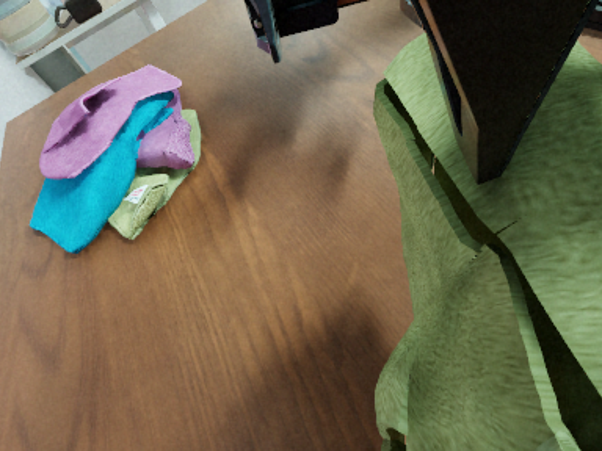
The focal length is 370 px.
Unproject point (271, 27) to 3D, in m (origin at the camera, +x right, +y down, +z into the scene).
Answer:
(-0.020, -0.133, 0.247)

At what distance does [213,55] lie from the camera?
64.8cm

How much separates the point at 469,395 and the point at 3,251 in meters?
0.60

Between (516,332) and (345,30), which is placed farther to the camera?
(345,30)

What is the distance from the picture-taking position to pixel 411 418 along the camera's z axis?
111mm

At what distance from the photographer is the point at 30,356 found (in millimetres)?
361

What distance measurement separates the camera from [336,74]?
19.36 inches

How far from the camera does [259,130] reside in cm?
47.0

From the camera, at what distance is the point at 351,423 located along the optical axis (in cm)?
24.4

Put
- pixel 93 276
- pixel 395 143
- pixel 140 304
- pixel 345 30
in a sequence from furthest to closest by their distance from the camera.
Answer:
pixel 345 30 > pixel 93 276 > pixel 140 304 > pixel 395 143

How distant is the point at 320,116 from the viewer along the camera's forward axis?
0.45 meters

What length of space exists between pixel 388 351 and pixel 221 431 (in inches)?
5.22

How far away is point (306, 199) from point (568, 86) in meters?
0.29

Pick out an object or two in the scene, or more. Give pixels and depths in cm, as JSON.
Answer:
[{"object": "round container", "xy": [36, 10], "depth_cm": 102.7}, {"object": "purple cloth", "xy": [105, 110], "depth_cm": 46.6}, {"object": "blue cloth", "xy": [63, 202], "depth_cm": 46.6}]

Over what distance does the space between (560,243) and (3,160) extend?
86.1cm

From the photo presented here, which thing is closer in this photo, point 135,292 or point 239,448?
point 239,448

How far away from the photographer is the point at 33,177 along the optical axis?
0.59 m

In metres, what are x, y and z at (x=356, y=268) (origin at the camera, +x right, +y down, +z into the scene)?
(0.046, 0.036, 0.311)
